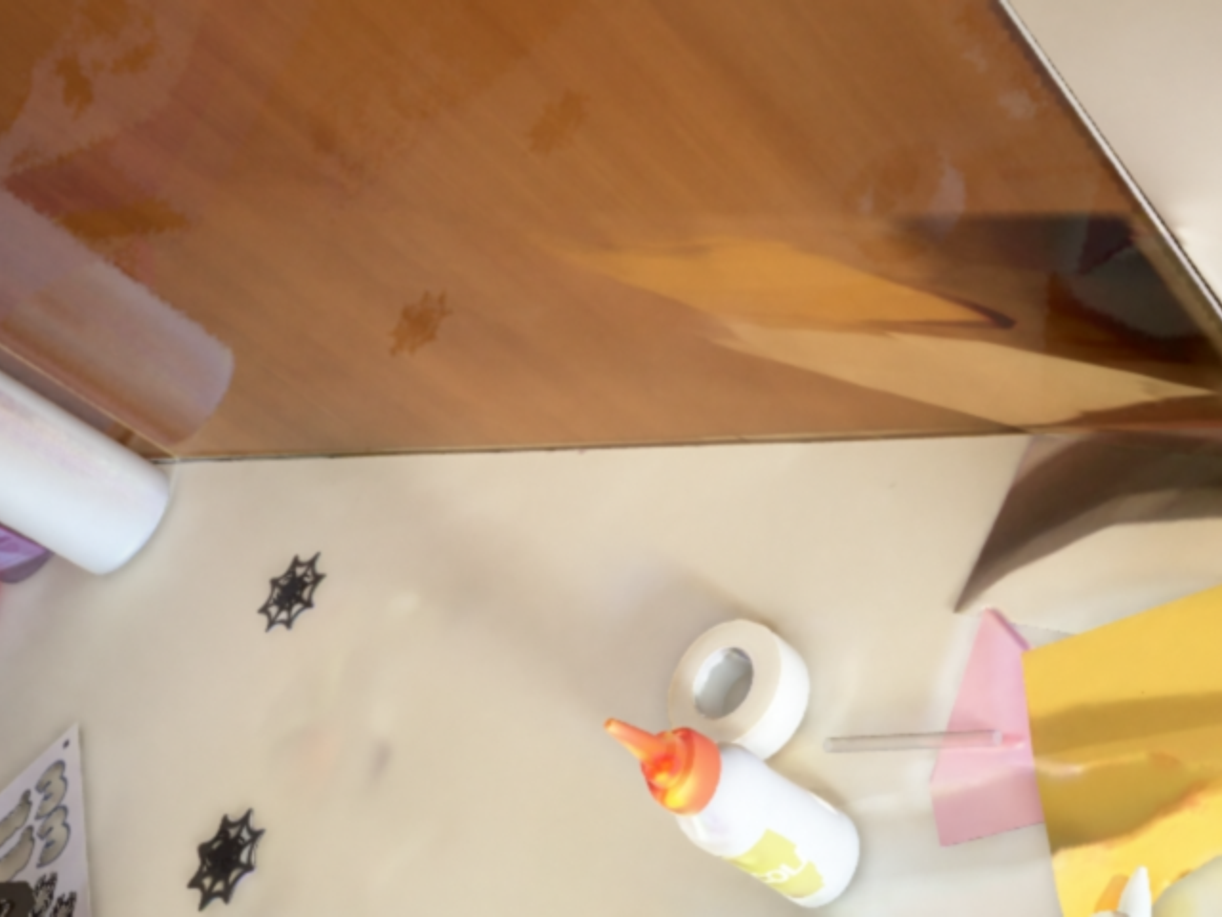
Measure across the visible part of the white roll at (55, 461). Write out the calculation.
Real span ≈ 9.5 cm
Opposite edges: (15, 528), (81, 420)
Span in pixels = √((81 - 15)² + (528 - 420)²) = 127 px
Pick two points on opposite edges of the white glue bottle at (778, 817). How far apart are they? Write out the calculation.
Real span ≈ 4.3 cm
Opposite edges: (746, 873), (797, 785)
Span in pixels = √((797 - 746)² + (873 - 785)²) = 102 px
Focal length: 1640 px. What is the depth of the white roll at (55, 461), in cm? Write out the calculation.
Depth = focal length × real span / span in pixels = 1640 × 9.5 / 127 = 122.7 cm
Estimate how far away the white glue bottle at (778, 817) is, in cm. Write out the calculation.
Depth = focal length × real span / span in pixels = 1640 × 4.3 / 102 = 69.1 cm
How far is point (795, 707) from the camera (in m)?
0.78
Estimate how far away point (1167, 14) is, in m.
0.51
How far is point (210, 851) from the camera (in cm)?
101.5
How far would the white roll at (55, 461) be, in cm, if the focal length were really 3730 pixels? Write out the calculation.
Depth = focal length × real span / span in pixels = 3730 × 9.5 / 127 = 279.0 cm
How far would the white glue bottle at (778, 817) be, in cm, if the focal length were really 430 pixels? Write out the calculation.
Depth = focal length × real span / span in pixels = 430 × 4.3 / 102 = 18.1 cm
